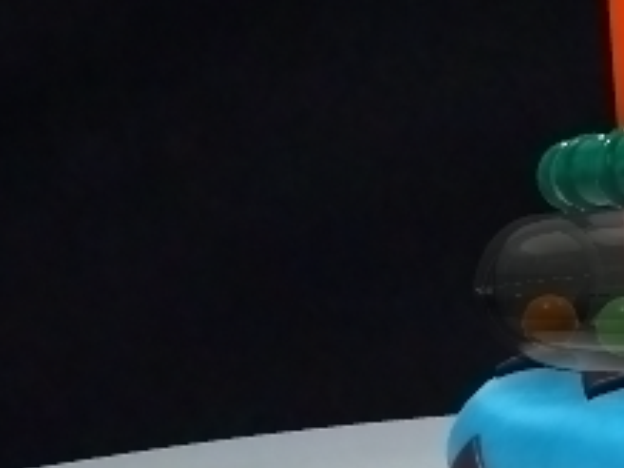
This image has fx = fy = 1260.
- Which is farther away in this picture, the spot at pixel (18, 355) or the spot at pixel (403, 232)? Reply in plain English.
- The spot at pixel (403, 232).
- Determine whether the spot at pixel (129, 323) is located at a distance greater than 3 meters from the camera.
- no
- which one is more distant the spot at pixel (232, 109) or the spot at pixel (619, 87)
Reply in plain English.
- The spot at pixel (232, 109), it's more distant.
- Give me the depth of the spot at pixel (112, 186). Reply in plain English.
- Maybe 1.29 meters.
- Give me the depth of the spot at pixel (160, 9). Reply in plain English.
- Around 1.32 meters.
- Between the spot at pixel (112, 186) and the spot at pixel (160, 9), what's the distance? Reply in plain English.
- The distance is about 0.19 meters.
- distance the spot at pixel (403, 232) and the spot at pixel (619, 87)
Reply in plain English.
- Approximately 1.26 meters.
